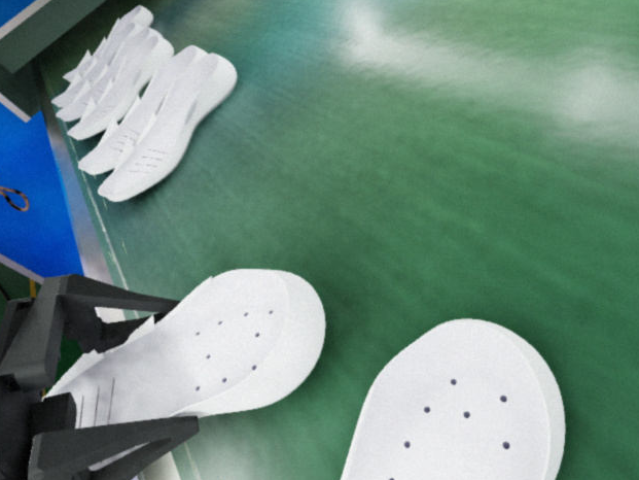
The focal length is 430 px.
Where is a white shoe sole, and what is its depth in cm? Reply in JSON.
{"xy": [205, 87], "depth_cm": 55.6}
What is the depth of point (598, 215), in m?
0.253
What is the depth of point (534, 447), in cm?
18.7
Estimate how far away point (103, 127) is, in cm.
69.7
